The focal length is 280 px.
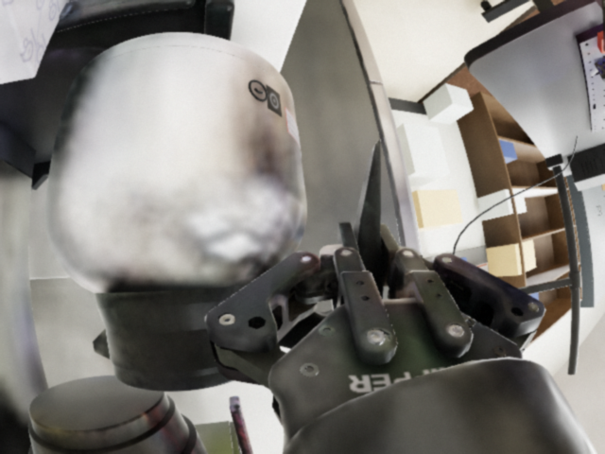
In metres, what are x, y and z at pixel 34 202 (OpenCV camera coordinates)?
(-0.377, -0.034, 0.271)

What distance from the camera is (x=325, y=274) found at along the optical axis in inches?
4.79

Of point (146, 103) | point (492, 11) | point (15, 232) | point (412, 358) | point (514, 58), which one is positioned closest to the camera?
point (412, 358)

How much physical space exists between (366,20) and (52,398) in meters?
1.486

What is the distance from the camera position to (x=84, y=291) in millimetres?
292

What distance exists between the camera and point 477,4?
0.846m

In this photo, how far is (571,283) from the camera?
574mm

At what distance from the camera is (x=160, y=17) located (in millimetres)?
122

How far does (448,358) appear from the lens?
2.77 inches

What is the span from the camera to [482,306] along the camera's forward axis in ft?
0.365

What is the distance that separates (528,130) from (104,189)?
68.1 cm

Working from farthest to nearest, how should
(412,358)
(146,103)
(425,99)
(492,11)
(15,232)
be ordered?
(425,99), (492,11), (15,232), (146,103), (412,358)

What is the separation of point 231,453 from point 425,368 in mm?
236

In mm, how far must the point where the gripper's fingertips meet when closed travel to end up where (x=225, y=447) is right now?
236

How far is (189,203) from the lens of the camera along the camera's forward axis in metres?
0.095

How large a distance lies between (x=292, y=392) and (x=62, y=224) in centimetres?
10.8

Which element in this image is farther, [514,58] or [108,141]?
[514,58]

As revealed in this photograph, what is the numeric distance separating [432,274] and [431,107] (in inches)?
78.61

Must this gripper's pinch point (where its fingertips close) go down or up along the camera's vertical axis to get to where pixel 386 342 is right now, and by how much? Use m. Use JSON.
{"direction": "down", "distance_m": 0.025}

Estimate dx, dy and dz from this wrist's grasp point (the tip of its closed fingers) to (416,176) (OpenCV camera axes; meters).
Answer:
(0.558, -0.270, 1.209)

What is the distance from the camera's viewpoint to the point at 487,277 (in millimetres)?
104

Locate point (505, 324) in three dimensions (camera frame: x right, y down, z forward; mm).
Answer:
(75, 36, 82)

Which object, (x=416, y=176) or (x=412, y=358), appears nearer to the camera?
(x=412, y=358)

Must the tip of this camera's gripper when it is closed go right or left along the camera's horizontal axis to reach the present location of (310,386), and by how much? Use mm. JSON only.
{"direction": "left", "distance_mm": 34}

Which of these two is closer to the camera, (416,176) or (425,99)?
(416,176)

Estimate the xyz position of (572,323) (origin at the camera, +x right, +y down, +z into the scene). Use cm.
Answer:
(84.1, 29.9, 56.1)

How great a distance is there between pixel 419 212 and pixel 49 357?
4.621ft
